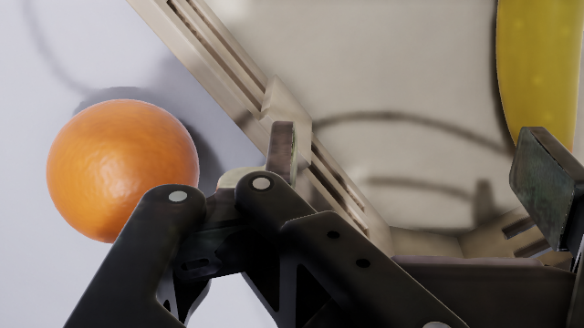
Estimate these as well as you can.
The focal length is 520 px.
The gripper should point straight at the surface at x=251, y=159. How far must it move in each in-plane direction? Shift 6 cm to the left and 6 cm down.
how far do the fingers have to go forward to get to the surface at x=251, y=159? Around 10 cm forward.
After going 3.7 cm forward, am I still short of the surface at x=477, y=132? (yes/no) Yes
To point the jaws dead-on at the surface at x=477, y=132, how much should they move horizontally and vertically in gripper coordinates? The in-plane displacement from the gripper axis to the surface at x=477, y=132 amounts to 6 cm to the right and 4 cm down.
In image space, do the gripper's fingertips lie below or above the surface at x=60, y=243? The gripper's fingertips appear above the surface at x=60, y=243 in the image.
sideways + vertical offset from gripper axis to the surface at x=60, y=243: Roughly 18 cm to the left and 12 cm down.
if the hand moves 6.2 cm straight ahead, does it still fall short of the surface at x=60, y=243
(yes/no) Yes
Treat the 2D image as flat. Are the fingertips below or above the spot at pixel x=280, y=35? In the 2D image, the fingertips are below the spot at pixel x=280, y=35.
